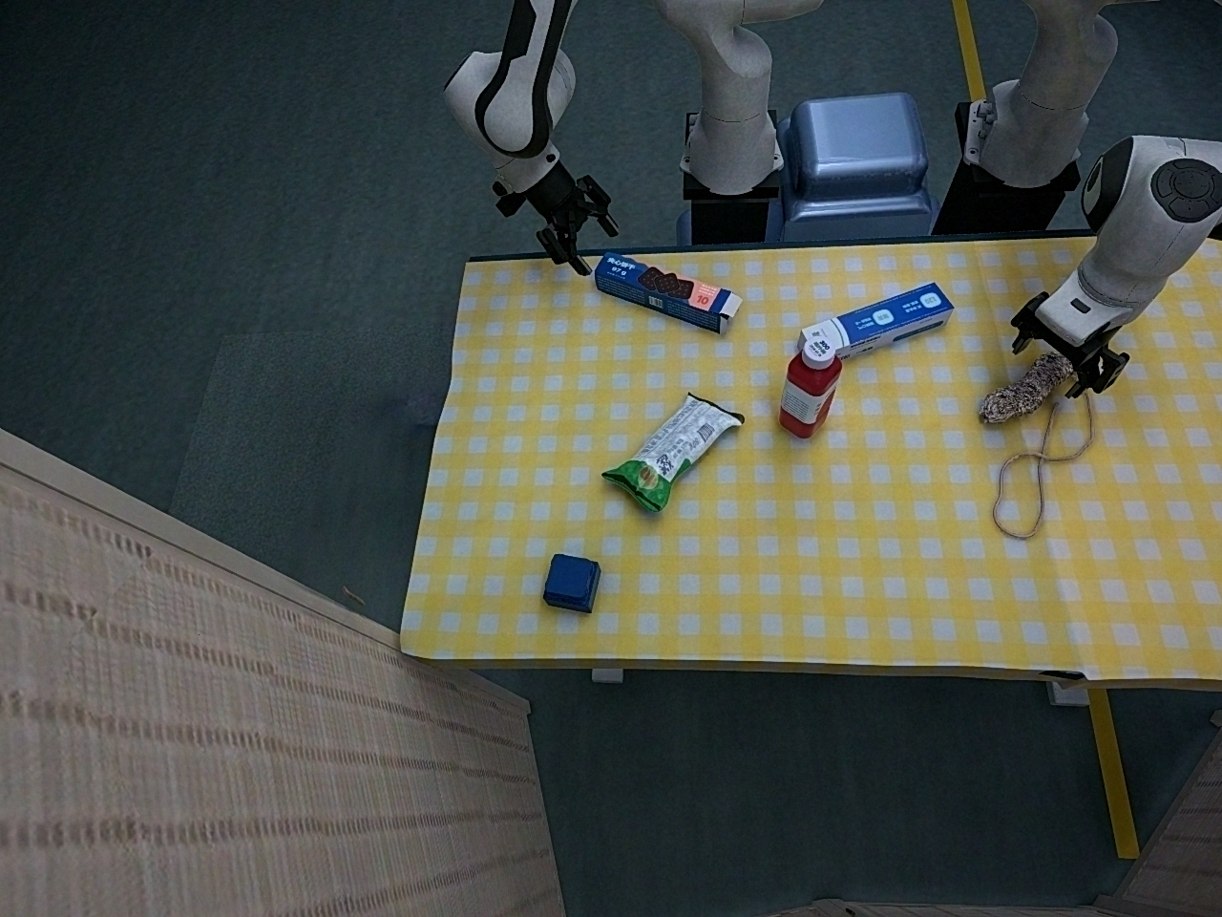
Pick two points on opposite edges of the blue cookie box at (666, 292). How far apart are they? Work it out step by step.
True size ≈ 25.0 cm
Endpoints: (595, 267), (733, 315)
Apparent size = √((733 - 595)² + (315 - 267)²) = 146 px
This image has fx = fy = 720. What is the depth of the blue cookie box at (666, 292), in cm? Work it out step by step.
Depth = focal length · true size / apparent size = 720 · 25.0 / 146 = 123.3 cm
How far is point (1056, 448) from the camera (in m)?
1.031
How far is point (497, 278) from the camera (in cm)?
128.5
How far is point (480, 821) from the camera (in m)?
1.086
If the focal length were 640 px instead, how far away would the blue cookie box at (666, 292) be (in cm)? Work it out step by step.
Depth = focal length · true size / apparent size = 640 · 25.0 / 146 = 109.6 cm
